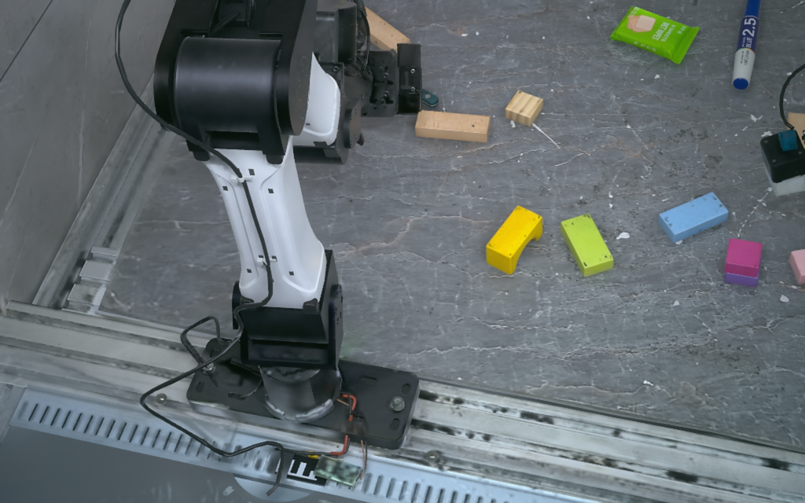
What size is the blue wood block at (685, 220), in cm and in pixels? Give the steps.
Real size ≈ 6.3 cm
Endpoints: (662, 230), (723, 204)
Apparent size = √((723 - 662)² + (230 - 204)²) = 66 px
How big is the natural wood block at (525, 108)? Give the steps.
Real size ≈ 3.3 cm
Endpoints: (509, 103), (538, 113)
Apparent size = √((538 - 509)² + (113 - 103)²) = 31 px
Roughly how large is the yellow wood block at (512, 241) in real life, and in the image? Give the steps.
Real size ≈ 6.5 cm
Endpoints: (493, 266), (535, 213)
Apparent size = √((535 - 493)² + (266 - 213)²) = 68 px
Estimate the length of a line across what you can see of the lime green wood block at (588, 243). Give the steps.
Real size ≈ 3.2 cm
Endpoints: (571, 252), (602, 237)
Apparent size = √((602 - 571)² + (252 - 237)²) = 34 px
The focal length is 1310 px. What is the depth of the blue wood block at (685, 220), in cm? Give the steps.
Distance = focal length · real size / apparent size = 1310 · 6.3 / 66 = 125.0 cm
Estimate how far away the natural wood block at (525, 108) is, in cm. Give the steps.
Distance = focal length · real size / apparent size = 1310 · 3.3 / 31 = 139.5 cm
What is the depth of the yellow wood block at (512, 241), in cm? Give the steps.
Distance = focal length · real size / apparent size = 1310 · 6.5 / 68 = 125.2 cm
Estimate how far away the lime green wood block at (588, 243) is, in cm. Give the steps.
Distance = focal length · real size / apparent size = 1310 · 3.2 / 34 = 123.3 cm
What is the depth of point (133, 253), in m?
1.305
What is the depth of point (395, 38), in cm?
144.2
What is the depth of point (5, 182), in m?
1.257
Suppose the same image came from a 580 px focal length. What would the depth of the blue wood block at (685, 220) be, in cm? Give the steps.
Distance = focal length · real size / apparent size = 580 · 6.3 / 66 = 55.4 cm
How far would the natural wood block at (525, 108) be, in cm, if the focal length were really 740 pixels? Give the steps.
Distance = focal length · real size / apparent size = 740 · 3.3 / 31 = 78.8 cm
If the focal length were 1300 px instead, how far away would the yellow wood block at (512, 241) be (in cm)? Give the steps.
Distance = focal length · real size / apparent size = 1300 · 6.5 / 68 = 124.3 cm
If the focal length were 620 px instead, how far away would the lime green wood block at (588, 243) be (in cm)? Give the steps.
Distance = focal length · real size / apparent size = 620 · 3.2 / 34 = 58.4 cm
